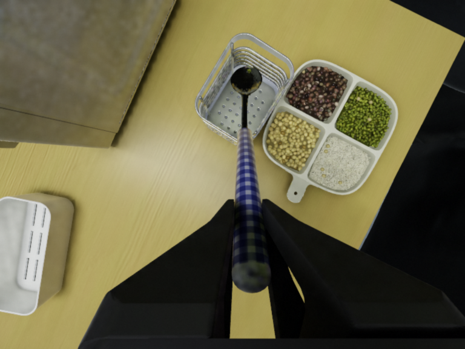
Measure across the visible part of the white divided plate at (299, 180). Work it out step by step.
Actual size ≈ 19.7 cm
Edges: (289, 200), (358, 76)
Size in the image = sqrt((358 - 289)^2 + (200 - 76)^2) = 142 px
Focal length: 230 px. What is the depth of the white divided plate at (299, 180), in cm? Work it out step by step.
Distance = focal length * actual size / size in the image = 230 * 19.7 / 142 = 31.9 cm
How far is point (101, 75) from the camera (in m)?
0.25
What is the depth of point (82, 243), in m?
0.36
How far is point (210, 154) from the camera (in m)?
0.35
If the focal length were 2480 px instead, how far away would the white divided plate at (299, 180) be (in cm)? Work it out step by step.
Distance = focal length * actual size / size in the image = 2480 * 19.7 / 142 = 344.1 cm
